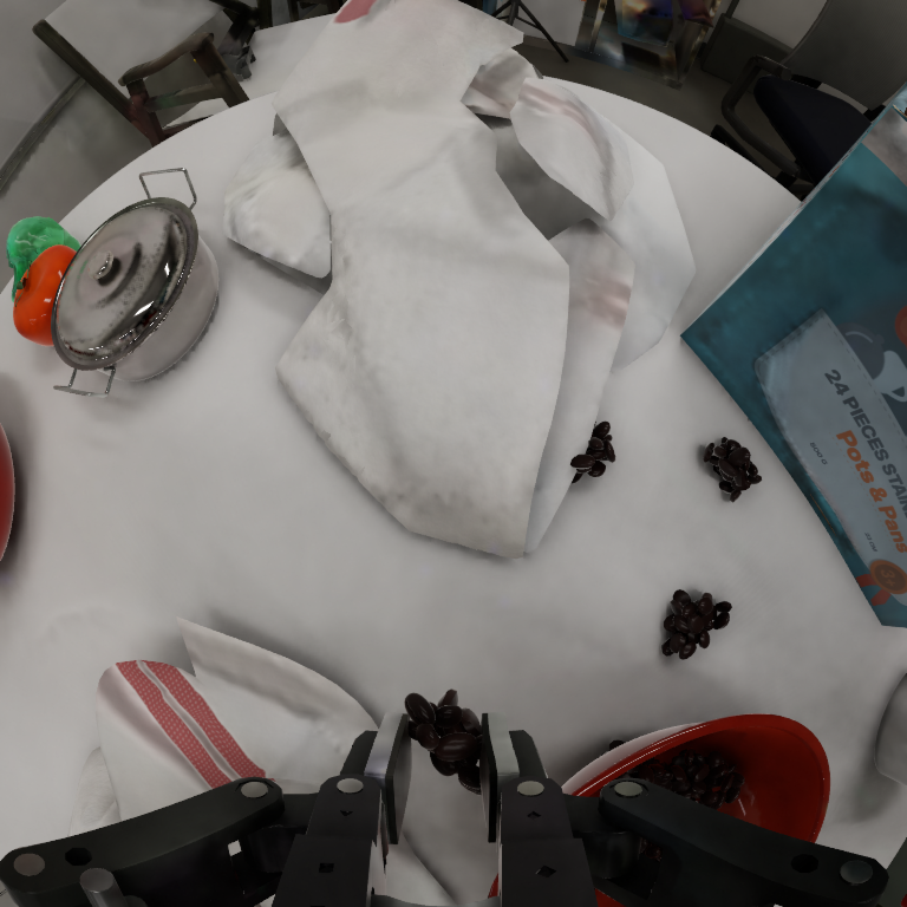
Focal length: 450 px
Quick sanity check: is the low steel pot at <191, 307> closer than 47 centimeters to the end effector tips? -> yes
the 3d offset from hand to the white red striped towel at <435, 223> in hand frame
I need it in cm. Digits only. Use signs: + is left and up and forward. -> (0.4, 17.4, 2.1)
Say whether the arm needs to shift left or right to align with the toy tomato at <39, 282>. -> left
